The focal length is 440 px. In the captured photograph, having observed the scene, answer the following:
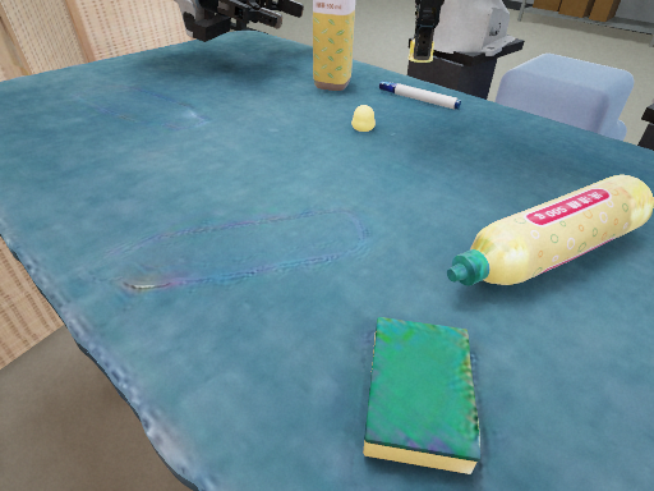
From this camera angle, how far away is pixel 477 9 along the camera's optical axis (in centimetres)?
87.5

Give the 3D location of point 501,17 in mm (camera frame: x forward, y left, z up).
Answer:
(933, -373, 488)

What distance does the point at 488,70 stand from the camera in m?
0.985

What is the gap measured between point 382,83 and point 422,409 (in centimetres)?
62.7

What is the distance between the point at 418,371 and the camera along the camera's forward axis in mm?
305

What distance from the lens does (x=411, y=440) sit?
0.875ft

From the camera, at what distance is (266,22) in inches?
27.85

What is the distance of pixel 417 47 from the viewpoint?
1.824ft

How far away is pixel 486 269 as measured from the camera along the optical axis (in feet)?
1.207

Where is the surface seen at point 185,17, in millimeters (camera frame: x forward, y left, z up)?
(774, 250, 404)

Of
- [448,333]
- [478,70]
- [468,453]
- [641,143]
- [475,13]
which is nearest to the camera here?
[468,453]

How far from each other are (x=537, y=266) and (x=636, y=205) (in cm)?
14.1

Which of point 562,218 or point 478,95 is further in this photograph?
point 478,95

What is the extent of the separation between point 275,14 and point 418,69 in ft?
1.347

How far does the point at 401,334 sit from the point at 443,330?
0.109ft

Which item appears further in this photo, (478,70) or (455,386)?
(478,70)

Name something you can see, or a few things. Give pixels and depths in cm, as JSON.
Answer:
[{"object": "yellow duck", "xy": [363, 118], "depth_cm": 63.3}, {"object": "white marker pen", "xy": [408, 90], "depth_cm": 74.9}, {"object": "yellow squeeze bottle", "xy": [593, 226], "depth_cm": 39.7}, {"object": "yellow drink bottle", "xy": [340, 56], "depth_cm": 72.8}]

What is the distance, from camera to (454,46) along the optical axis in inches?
36.00
